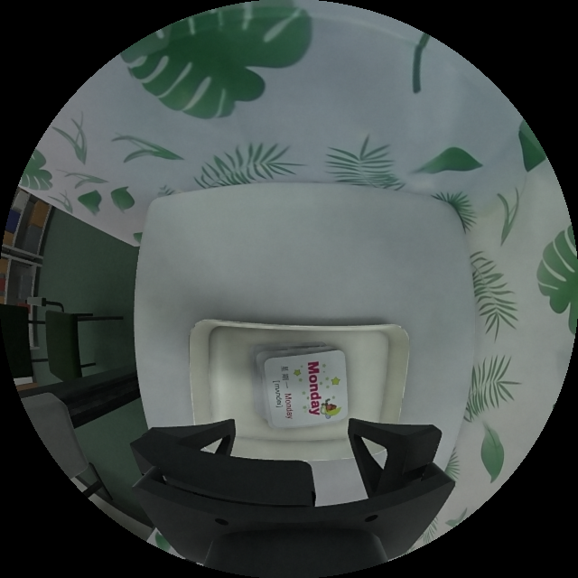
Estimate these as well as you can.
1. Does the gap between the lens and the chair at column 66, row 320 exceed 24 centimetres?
Yep.
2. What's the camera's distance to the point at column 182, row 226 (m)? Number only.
0.272
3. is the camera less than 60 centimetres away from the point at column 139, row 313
Yep.
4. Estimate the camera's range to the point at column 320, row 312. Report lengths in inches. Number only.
10.0
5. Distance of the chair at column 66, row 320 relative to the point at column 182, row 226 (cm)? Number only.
101.7
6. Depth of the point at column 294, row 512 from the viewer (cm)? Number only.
2.8
